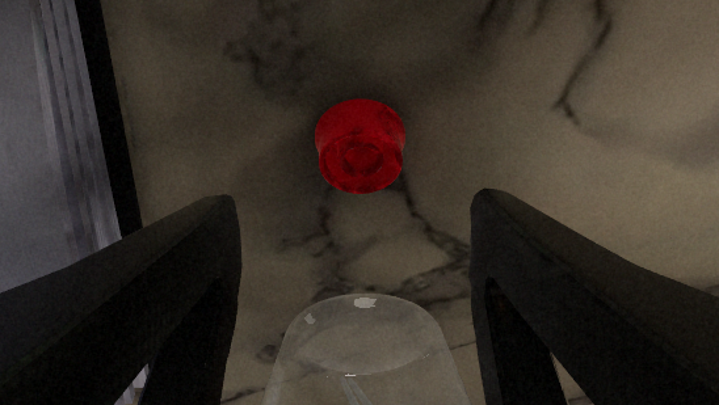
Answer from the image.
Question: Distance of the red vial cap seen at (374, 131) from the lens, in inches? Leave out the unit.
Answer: 3.8

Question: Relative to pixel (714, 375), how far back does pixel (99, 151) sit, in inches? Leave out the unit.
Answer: 2.8

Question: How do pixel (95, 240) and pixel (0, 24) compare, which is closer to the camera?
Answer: pixel (0, 24)

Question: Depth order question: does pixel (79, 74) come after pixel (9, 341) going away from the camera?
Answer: Yes.

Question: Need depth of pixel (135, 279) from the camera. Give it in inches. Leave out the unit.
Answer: 2.0

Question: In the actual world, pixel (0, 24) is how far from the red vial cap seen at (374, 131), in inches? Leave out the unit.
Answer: 2.3

